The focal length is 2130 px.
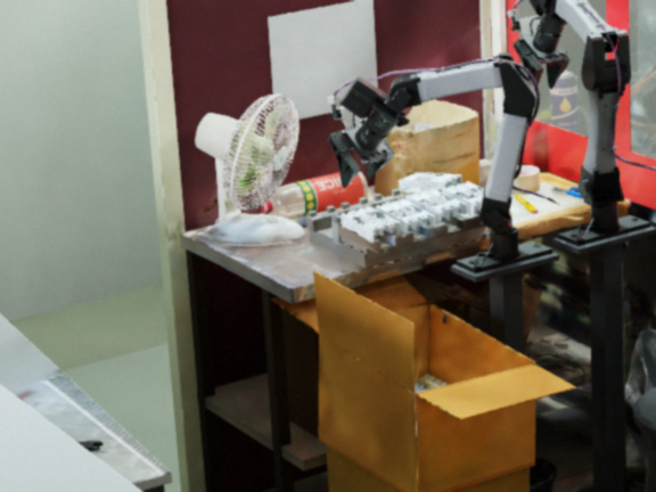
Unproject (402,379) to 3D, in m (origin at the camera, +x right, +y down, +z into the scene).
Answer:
(0.153, 0.274, 4.372)

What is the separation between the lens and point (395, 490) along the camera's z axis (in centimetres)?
452.4

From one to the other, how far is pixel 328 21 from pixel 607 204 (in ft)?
2.817

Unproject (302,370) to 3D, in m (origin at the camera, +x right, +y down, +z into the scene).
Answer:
(-0.059, 0.287, 4.913)

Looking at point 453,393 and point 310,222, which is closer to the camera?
point 453,393

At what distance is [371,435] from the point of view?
4.541 meters

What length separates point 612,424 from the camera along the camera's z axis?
4.956m

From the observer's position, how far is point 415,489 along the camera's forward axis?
4416 mm

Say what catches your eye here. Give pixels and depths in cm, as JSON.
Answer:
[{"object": "white desk fan", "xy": [237, 147], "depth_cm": 495.8}, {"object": "open brown cardboard box", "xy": [386, 366], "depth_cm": 442.4}, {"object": "grey metal mould plate", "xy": [404, 245], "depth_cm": 475.1}]

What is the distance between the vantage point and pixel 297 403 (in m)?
4.968

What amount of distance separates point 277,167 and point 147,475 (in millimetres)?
1078

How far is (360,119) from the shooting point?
15.450ft

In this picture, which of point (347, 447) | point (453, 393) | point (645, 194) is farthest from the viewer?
point (645, 194)

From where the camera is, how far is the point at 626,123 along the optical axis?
16.668 ft

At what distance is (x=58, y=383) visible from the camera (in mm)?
4560

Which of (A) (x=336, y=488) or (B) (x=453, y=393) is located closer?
(B) (x=453, y=393)

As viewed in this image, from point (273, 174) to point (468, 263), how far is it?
1.810 ft

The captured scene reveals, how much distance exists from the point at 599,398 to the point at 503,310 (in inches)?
15.88
